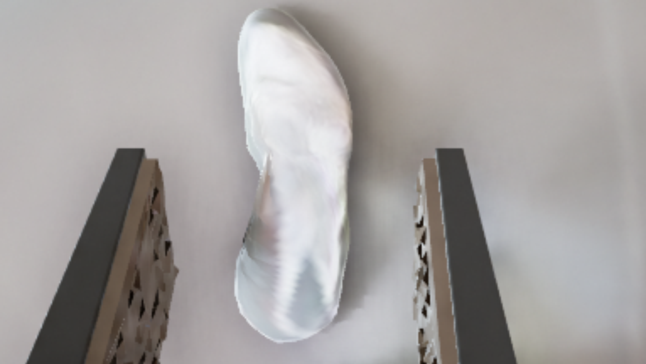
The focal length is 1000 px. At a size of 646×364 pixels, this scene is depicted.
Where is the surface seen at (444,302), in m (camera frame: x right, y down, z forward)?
(0.015, 0.015, 0.122)

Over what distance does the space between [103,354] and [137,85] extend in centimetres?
7.0

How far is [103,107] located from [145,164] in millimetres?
33

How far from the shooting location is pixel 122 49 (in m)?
0.177

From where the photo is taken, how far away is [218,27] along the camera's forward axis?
0.579 feet

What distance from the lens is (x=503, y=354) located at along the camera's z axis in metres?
0.114

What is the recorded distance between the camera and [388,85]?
0.174 m

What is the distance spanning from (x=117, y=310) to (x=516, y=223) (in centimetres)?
7.6

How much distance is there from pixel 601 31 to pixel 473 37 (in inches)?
0.89

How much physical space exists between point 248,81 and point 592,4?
0.062m

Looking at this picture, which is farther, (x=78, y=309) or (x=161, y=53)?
(x=161, y=53)

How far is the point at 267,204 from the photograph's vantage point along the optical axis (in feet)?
0.532

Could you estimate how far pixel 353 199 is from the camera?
0.564 ft

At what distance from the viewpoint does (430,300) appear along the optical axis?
0.125 m

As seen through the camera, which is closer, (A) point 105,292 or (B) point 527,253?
(A) point 105,292

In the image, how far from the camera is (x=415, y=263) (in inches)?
5.91

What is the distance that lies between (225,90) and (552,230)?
0.201 ft

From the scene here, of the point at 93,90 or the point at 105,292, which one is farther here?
the point at 93,90

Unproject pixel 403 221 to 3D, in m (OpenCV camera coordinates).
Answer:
(0.014, 0.007, 0.171)

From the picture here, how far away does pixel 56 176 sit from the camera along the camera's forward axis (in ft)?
0.571

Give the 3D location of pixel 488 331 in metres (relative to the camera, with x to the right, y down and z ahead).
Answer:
(0.019, 0.018, 0.117)
